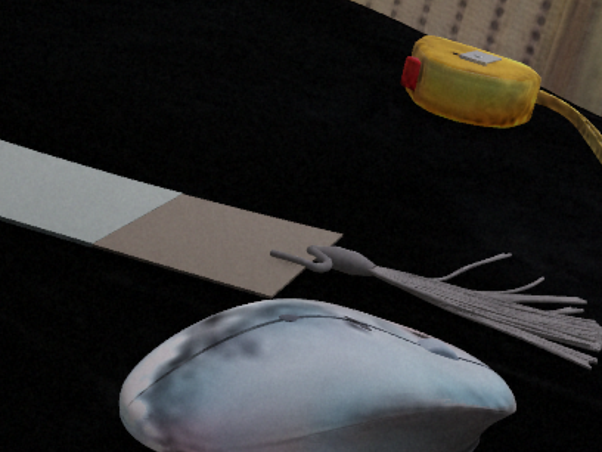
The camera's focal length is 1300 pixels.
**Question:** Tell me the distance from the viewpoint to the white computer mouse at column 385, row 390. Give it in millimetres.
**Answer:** 312 mm.

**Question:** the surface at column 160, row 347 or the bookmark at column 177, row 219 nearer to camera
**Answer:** The surface at column 160, row 347.

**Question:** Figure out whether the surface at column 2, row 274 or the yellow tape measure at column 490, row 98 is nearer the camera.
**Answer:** The surface at column 2, row 274.

